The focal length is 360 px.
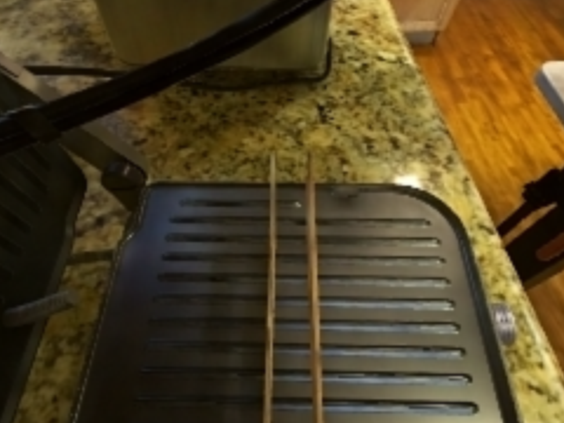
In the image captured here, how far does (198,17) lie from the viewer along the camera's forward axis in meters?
0.393

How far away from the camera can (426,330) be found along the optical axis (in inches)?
8.33

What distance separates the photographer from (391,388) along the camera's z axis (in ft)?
0.638

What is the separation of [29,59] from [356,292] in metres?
0.501

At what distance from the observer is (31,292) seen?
20.8cm

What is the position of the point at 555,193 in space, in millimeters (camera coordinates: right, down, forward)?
(381, -19, 516)

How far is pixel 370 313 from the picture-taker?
21.7 cm

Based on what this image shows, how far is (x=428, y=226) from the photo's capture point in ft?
0.824

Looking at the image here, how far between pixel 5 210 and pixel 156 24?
0.286m

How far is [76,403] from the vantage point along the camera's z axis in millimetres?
187

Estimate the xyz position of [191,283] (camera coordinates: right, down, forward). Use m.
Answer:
(-0.058, 0.048, 0.227)

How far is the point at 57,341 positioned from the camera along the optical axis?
0.283m

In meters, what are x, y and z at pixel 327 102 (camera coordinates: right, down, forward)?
(0.054, -0.127, 0.448)

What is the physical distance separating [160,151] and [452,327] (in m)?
0.322

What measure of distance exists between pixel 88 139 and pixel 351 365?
0.709 feet

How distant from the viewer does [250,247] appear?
9.48 inches
